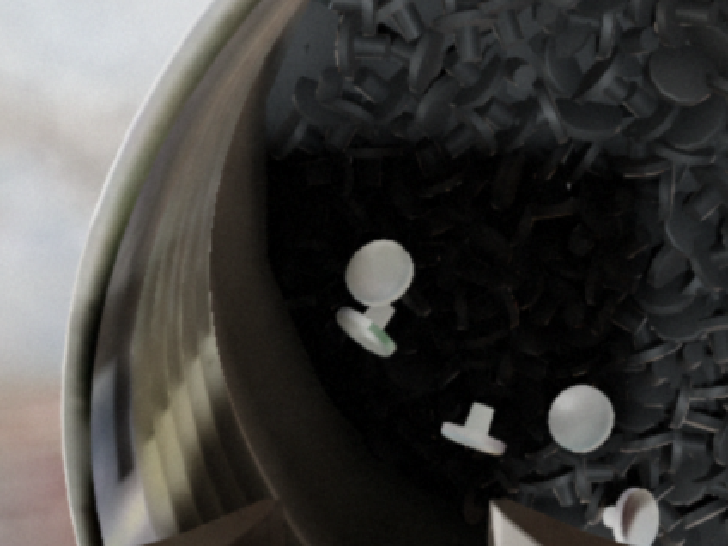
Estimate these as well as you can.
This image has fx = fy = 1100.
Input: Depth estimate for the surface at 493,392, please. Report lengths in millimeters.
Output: roughly 272 mm
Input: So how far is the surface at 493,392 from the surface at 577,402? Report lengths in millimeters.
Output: roughly 22 mm
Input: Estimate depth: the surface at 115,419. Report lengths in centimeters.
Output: roughly 15.8 cm
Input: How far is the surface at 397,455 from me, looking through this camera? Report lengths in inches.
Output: roughly 11.2 in
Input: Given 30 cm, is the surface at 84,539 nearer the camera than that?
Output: yep
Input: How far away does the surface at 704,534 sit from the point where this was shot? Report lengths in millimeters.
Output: roughly 291 mm
